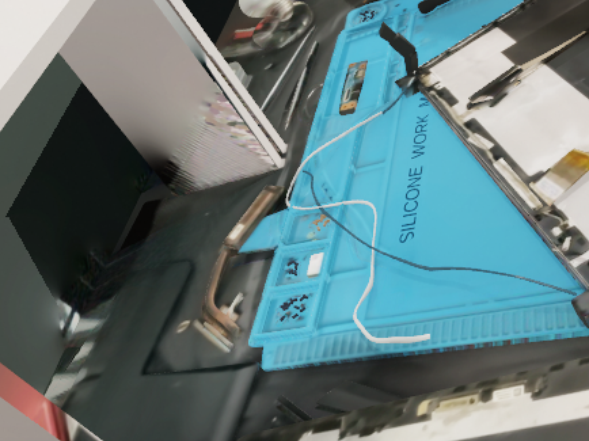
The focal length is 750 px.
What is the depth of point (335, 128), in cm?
68.5
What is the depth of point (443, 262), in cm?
50.6
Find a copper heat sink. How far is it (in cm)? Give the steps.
Pixel: (263, 198)
Opposite edges: (232, 248), (279, 186)
Apparent size = √((279 - 232)² + (248 - 186)²) = 78 px
Actual size ≈ 6.8 cm
Depth = focal length · actual size / apparent size = 750 · 6.8 / 78 = 65.4 cm
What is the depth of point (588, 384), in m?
0.331
